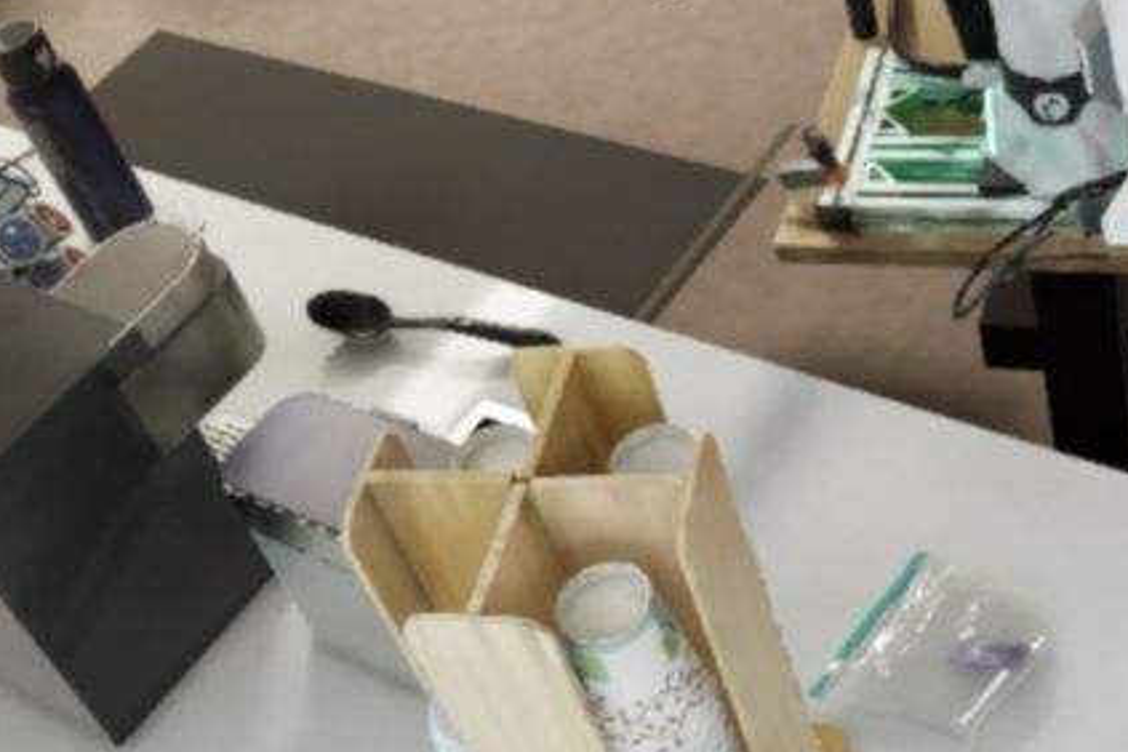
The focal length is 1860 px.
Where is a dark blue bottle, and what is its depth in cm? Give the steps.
Position in the image: (57, 94)
Edge pixels: (5, 101), (68, 62)
Size in pixels = √((68 - 5)² + (101 - 62)²) = 74 px
True size ≈ 8.2 cm
Depth = focal length × true size / size in pixels = 1860 × 8.2 / 74 = 206.1 cm
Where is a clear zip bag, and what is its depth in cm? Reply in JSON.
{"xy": [964, 638], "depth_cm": 150.2}
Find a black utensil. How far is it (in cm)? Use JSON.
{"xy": [326, 308], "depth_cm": 199.9}
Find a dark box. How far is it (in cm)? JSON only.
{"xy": [102, 534], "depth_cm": 158.3}
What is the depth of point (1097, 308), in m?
2.013
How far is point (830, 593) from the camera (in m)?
1.600
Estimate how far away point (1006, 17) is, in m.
1.765
